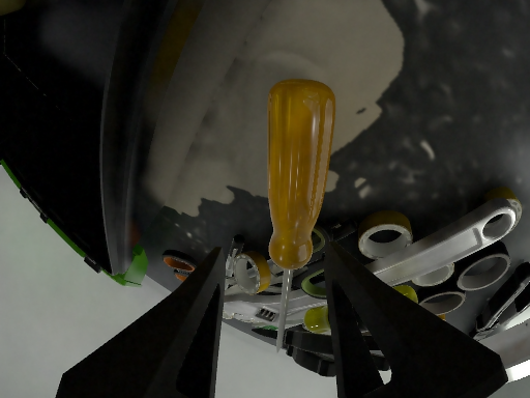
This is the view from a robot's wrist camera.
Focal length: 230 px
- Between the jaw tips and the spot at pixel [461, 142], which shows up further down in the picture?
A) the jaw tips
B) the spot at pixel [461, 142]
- A) the jaw tips
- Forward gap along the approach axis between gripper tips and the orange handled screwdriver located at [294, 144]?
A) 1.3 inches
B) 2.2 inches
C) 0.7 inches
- C) 0.7 inches
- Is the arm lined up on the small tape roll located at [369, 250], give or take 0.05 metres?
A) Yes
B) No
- B) No
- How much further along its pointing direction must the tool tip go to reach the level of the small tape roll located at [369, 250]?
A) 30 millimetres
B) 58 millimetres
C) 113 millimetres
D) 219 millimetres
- A) 30 millimetres
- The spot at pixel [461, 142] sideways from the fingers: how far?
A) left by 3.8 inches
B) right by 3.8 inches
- B) right by 3.8 inches
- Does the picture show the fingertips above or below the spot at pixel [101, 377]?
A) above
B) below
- A) above
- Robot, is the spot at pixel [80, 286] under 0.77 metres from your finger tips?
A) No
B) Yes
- B) Yes
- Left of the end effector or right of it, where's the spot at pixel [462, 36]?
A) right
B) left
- A) right
